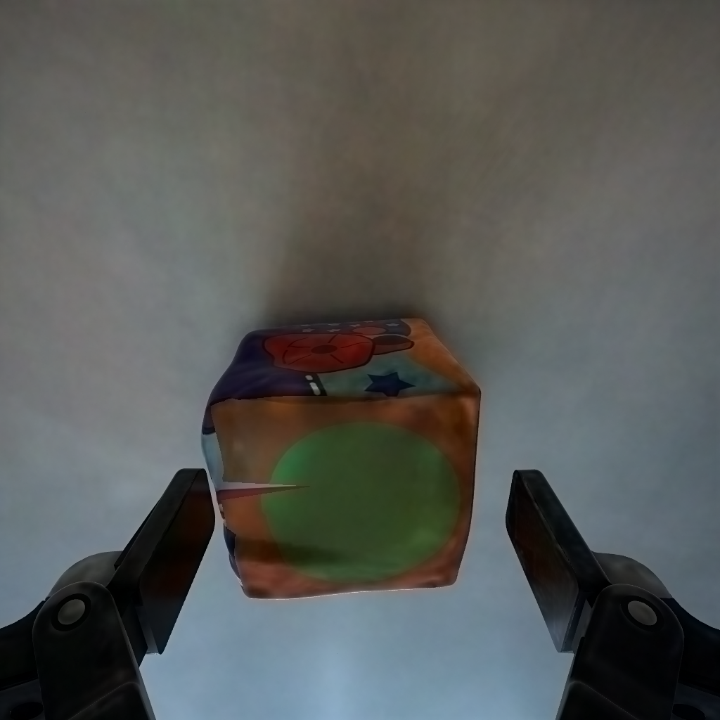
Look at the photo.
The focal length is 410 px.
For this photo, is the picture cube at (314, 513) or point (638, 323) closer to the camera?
the picture cube at (314, 513)
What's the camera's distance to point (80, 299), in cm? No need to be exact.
approximately 18cm
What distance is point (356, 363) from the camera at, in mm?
approximately 130mm
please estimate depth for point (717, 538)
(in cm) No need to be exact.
approximately 24cm
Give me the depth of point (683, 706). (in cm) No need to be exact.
approximately 7cm
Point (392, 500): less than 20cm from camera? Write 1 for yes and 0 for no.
1
